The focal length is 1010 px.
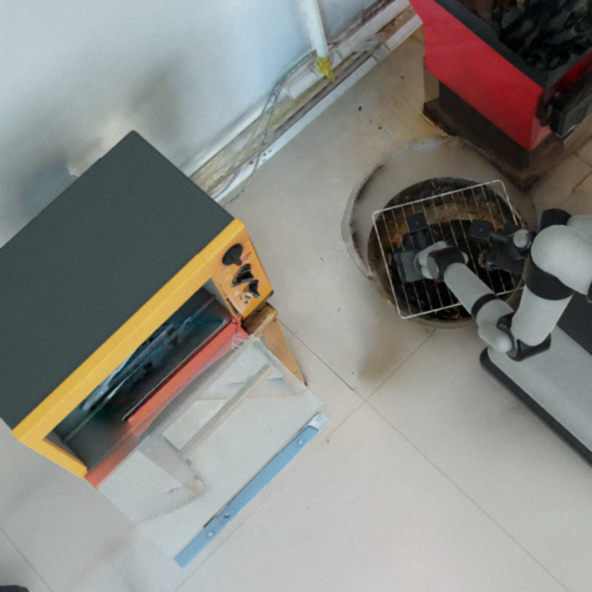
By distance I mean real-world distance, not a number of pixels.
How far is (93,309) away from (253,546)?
32.41 inches

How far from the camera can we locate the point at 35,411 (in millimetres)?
1597

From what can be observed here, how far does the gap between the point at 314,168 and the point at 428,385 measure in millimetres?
641

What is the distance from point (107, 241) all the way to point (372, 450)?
87.6 centimetres

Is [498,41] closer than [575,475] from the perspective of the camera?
Yes

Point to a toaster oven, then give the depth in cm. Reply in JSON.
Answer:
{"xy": [132, 237], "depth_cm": 169.0}

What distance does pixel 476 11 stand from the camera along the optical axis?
6.466 feet

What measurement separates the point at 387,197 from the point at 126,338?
1058 mm

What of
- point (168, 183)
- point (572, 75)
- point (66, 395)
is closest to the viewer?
point (66, 395)

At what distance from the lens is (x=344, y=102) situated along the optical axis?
8.599ft

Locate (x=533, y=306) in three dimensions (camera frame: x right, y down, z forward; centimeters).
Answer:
(39.4, 1.7, 167.1)

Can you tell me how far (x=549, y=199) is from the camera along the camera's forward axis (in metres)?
2.437

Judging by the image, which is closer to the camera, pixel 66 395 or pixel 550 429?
pixel 66 395

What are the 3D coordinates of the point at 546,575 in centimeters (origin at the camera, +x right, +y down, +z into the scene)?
(52.7, 58.7, 212.1)

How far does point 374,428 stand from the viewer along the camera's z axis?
7.516 feet

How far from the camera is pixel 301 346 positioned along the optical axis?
238.9 cm

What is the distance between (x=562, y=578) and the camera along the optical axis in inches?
83.25

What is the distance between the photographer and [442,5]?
2.054m
